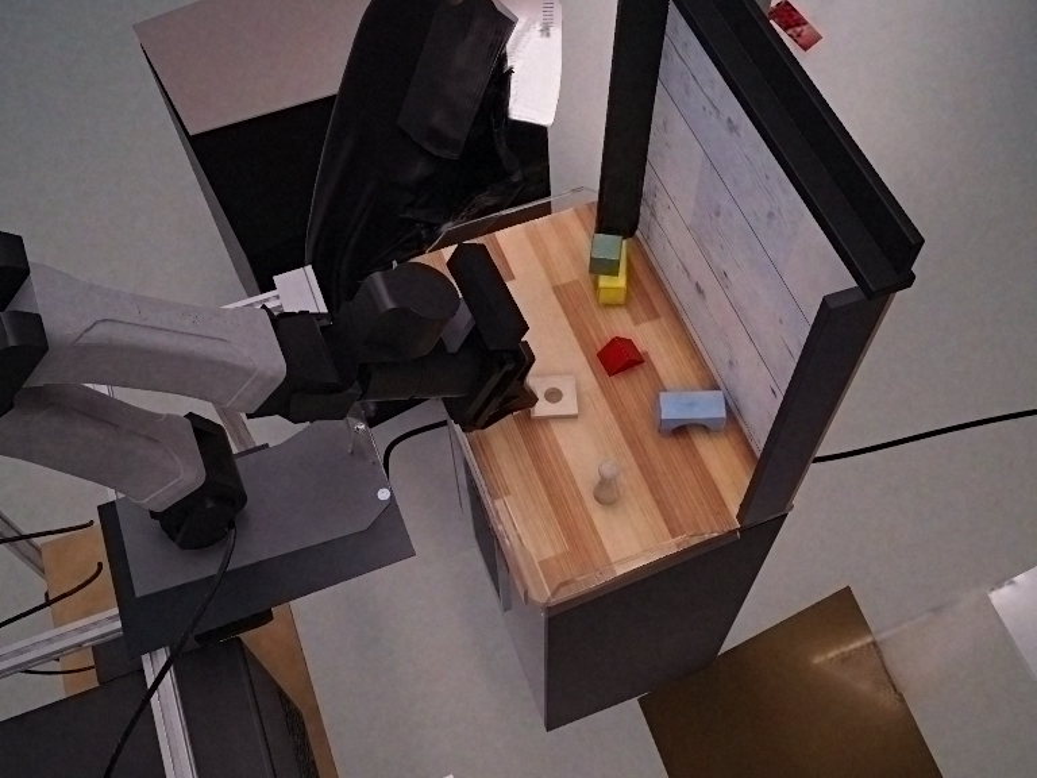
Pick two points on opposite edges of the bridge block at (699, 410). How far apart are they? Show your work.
True size ~ 6.4 cm
Endpoints: (656, 412), (726, 410)
Size in the image = sqrt((726 - 656)**2 + (412 - 410)**2) = 70 px
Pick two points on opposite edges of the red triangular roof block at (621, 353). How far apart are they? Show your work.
True size ~ 3.9 cm
Endpoints: (602, 366), (635, 345)
Size in the image = sqrt((635 - 602)**2 + (366 - 345)**2) = 39 px
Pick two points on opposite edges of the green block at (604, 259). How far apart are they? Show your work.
True size ~ 3.9 cm
Endpoints: (603, 275), (607, 235)
Size in the image = sqrt((607 - 603)**2 + (275 - 235)**2) = 40 px
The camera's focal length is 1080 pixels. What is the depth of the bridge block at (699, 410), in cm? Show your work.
Depth = focal length * true size / size in the image = 1080 * 6.4 / 70 = 98.7 cm
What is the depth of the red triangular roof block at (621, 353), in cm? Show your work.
Depth = focal length * true size / size in the image = 1080 * 3.9 / 39 = 108.0 cm
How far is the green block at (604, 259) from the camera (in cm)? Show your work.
Depth = focal length * true size / size in the image = 1080 * 3.9 / 40 = 105.3 cm
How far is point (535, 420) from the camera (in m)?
1.033
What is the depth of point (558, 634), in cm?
104.9
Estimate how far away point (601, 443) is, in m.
1.020
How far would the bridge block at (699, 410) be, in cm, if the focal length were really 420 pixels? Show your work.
Depth = focal length * true size / size in the image = 420 * 6.4 / 70 = 38.4 cm
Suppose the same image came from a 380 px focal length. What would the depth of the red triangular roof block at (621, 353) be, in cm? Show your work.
Depth = focal length * true size / size in the image = 380 * 3.9 / 39 = 38.0 cm
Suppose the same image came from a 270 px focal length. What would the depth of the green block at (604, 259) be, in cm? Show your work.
Depth = focal length * true size / size in the image = 270 * 3.9 / 40 = 26.3 cm
